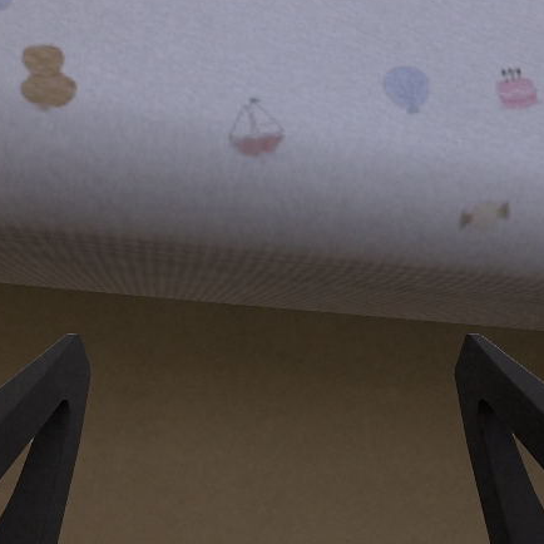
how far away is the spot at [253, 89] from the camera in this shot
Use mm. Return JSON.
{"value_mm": 233}

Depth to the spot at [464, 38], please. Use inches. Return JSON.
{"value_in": 10.3}

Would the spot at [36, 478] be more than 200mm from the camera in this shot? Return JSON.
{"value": false}

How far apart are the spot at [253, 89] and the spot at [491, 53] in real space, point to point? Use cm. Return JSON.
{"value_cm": 12.3}

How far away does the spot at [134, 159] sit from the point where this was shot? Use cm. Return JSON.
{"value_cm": 22.0}

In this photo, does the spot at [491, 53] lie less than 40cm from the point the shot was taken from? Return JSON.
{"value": true}

